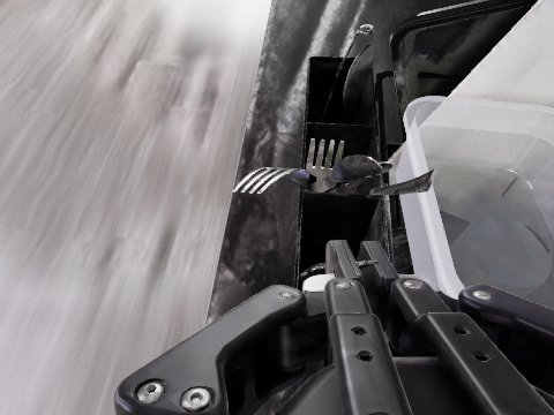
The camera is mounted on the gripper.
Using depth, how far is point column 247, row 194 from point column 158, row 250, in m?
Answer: 1.013
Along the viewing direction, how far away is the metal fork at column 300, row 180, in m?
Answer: 0.281
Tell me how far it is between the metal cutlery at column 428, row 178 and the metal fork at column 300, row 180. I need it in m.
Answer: 0.097
